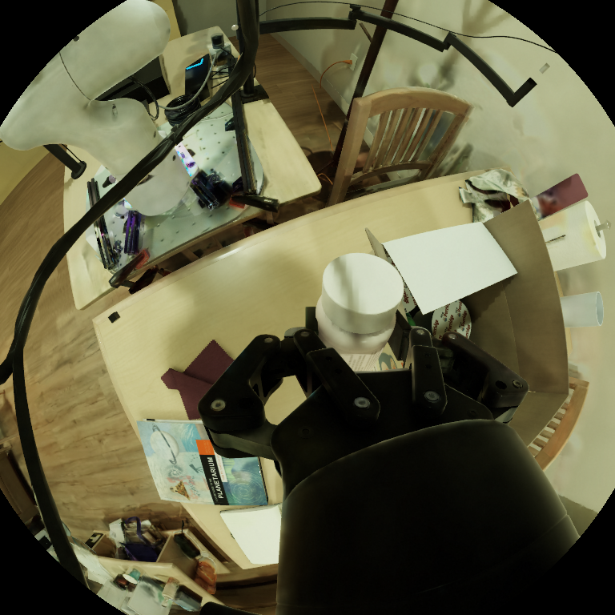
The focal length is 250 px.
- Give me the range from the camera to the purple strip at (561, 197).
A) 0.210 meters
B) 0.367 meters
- B
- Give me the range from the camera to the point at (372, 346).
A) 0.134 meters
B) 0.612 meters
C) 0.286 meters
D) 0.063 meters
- A
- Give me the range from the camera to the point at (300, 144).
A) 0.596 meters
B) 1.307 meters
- B
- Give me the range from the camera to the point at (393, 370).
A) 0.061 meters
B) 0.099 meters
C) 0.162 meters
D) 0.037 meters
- B
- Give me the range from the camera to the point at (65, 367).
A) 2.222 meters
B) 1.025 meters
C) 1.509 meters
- B
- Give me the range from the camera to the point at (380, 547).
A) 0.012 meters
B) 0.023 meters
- B
